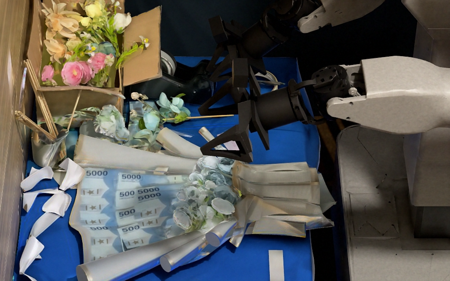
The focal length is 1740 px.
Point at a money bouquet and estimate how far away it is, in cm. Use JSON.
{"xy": [170, 225], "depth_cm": 310.7}
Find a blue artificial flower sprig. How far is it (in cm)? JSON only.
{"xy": [149, 118], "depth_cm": 329.6}
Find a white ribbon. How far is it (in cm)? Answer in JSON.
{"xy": [30, 251], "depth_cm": 305.0}
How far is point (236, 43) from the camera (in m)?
3.208
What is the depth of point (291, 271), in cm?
307.1
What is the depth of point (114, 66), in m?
3.412
